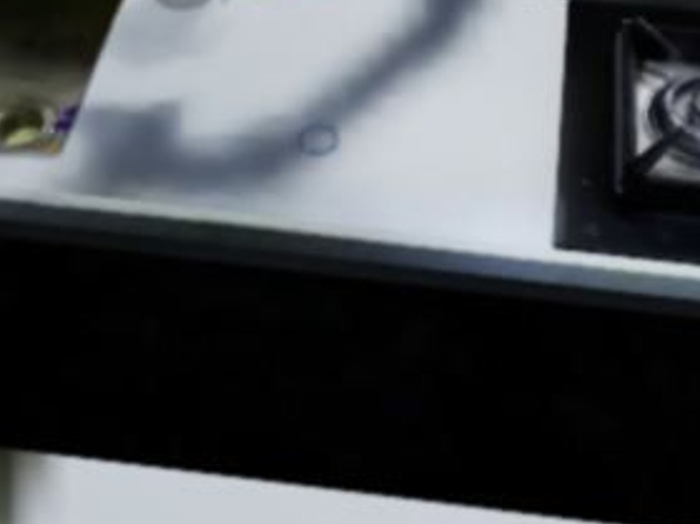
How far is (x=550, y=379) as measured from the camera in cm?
167.9

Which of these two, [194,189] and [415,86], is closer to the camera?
[194,189]

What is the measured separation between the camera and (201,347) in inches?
68.89

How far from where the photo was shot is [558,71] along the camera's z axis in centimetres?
105.4

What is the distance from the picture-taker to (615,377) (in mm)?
1674

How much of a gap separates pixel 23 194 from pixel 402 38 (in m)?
0.468

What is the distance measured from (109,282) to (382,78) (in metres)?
0.969

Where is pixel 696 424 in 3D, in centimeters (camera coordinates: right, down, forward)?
(64.3, 30.3, 161.7)

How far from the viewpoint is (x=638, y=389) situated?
1659 millimetres

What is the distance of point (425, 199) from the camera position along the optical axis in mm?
965

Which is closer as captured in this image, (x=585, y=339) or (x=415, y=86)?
(x=415, y=86)

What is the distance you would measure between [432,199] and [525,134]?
0.141 m

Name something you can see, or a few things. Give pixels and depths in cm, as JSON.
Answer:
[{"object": "black stove fixture", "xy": [628, 179], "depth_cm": 91.5}]

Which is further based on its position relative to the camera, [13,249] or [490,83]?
[13,249]

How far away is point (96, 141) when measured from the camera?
102.4cm

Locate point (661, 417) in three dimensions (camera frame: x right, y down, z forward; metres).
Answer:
(0.580, 0.290, 1.628)

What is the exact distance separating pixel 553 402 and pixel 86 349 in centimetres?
89.3

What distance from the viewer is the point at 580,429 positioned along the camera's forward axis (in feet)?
5.327
